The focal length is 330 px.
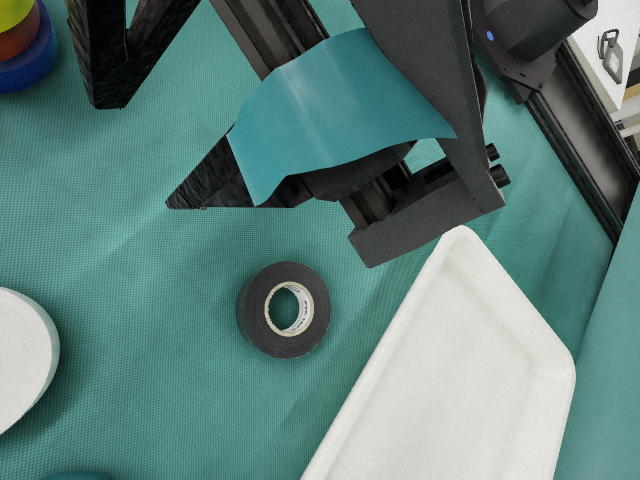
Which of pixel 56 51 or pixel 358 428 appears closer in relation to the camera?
pixel 56 51

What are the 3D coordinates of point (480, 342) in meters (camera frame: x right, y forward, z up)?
(0.166, 0.341, -0.106)

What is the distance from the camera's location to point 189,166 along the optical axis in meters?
0.233

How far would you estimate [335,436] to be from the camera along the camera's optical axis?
0.209 metres

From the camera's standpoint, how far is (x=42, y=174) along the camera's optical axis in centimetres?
19.2

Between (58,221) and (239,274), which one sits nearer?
(58,221)

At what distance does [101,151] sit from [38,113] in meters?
0.037

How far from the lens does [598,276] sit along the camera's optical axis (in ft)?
1.633

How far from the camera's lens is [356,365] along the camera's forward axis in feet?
0.887

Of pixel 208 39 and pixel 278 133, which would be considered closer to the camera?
pixel 278 133

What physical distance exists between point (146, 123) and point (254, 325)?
0.155 meters

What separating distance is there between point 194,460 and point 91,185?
181 millimetres

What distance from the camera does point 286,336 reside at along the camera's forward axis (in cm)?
22.5

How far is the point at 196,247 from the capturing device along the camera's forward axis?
22.6 cm

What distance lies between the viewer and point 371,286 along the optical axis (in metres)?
0.291

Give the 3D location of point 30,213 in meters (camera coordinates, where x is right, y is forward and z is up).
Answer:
(-0.163, 0.186, 0.015)

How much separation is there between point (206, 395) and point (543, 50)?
0.554 meters
